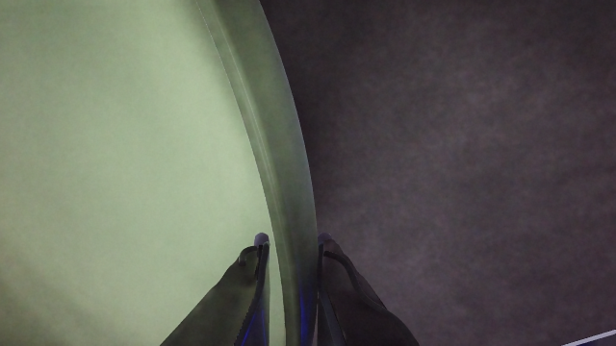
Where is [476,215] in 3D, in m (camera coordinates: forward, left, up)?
(0.155, -0.044, -0.011)

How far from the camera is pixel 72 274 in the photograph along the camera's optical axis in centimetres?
17.9

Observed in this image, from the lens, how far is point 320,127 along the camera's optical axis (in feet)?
0.542

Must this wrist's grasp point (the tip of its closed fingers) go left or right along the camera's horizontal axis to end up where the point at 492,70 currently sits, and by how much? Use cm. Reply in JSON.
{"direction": "right", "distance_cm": 4.6}

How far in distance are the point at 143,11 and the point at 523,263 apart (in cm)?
11.0

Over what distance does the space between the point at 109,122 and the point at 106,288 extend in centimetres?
5.8

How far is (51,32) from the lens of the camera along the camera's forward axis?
132 millimetres

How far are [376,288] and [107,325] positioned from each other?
0.081 m

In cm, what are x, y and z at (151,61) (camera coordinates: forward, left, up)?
(11.6, 3.0, 2.2)

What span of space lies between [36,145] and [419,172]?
0.102 metres

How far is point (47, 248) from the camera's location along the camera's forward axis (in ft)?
0.596

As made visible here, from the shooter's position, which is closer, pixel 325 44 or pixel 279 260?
pixel 279 260

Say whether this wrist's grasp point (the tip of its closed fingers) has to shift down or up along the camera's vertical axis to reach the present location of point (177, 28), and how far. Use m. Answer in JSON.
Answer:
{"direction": "up", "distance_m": 0.042}

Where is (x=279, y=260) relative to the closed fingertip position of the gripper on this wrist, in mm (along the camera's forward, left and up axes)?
(-23, 1, 4)

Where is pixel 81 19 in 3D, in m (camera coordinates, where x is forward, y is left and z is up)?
(0.124, 0.047, 0.032)

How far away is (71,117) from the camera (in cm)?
14.2

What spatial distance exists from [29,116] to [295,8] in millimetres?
74

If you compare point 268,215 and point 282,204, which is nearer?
point 282,204

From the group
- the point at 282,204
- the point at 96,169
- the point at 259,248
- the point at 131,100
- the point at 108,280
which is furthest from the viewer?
the point at 108,280

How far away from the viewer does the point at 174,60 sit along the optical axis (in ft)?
0.367

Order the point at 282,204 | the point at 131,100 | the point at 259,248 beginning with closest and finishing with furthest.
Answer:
1. the point at 282,204
2. the point at 259,248
3. the point at 131,100

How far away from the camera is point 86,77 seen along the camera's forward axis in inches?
5.18

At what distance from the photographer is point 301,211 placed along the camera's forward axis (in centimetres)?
8.2

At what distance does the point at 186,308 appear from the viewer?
14.8 cm

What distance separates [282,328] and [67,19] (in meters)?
0.079

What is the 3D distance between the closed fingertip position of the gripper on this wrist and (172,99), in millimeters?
41

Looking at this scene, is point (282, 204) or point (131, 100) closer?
point (282, 204)
